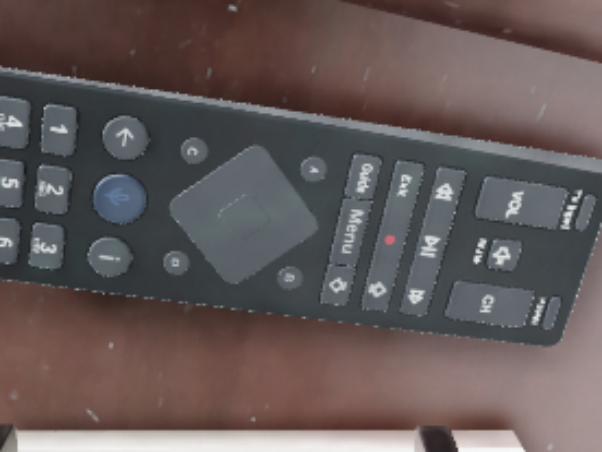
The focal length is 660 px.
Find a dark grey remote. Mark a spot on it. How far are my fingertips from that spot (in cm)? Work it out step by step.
Where the fingertips would meet: pixel (218, 420), depth ≈ 15.6 cm
Dark grey remote: pixel (225, 217), depth ≈ 14.3 cm
Forward = object depth - fingertip depth = 14.3 - 15.6 = -1.3 cm
Right of the fingertips ≈ 0.2 cm
Down from the fingertips ≈ -4.9 cm
Distance = √(forward² + right² + down²) = √((-1.3)² + 0.2² + (-4.9)²) = 5.1 cm
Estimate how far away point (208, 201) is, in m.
0.142
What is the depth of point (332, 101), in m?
0.159
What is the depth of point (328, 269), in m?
0.148
